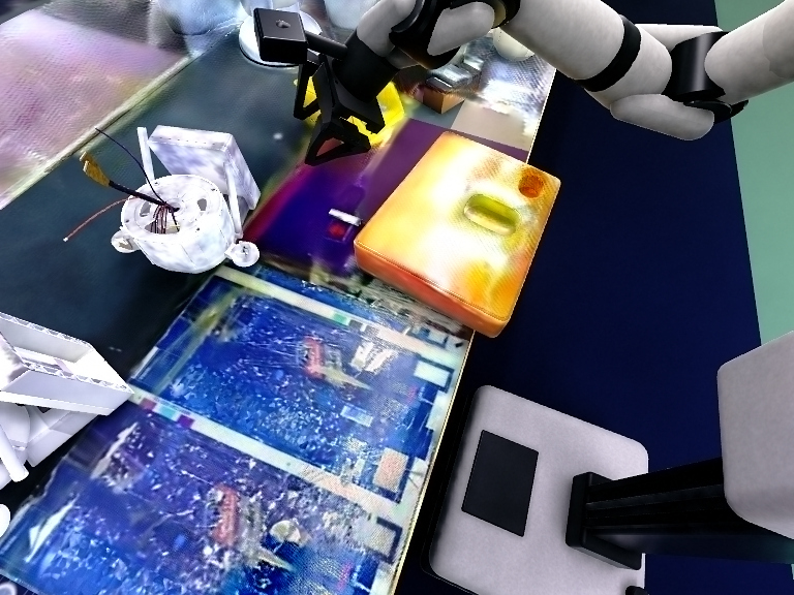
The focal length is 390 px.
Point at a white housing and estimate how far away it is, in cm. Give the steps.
Location: (202, 189)
Opposite edges: (182, 271), (199, 130)
Apparent size = sqrt((199 - 182)^2 + (271 - 130)^2) = 142 px
True size: about 19.0 cm
Depth = focal length * true size / apparent size = 390 * 19.0 / 142 = 52.2 cm
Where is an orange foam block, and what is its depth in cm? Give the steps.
Location: (476, 211)
Opposite edges: (392, 192), (531, 261)
Apparent size = sqrt((531 - 392)^2 + (261 - 192)^2) = 155 px
True size: about 21.9 cm
Depth = focal length * true size / apparent size = 390 * 21.9 / 155 = 55.1 cm
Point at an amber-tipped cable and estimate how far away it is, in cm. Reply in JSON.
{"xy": [94, 171], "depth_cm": 39.3}
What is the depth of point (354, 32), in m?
0.378
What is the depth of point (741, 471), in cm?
36.1
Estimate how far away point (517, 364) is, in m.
1.311
